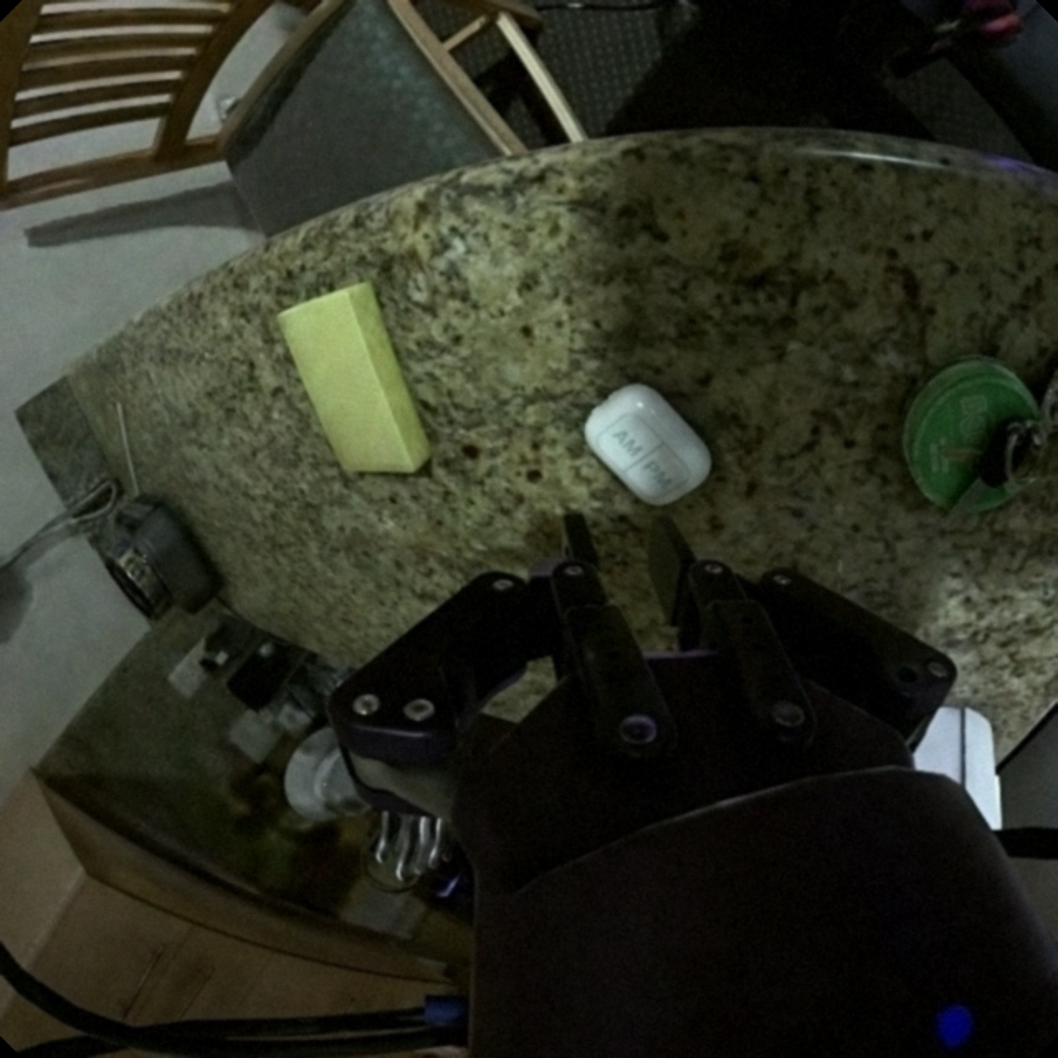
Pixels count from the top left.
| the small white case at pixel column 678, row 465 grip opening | 5.8 cm |
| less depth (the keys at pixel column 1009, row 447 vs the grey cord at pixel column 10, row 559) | the keys |
